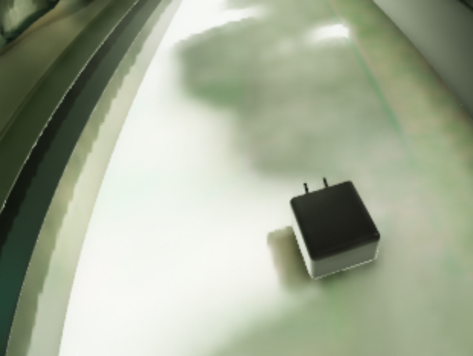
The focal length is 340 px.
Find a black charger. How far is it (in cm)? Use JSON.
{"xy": [318, 226], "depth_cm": 17.7}
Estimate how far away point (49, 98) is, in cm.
12.2
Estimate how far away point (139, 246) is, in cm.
22.5
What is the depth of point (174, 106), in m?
0.33
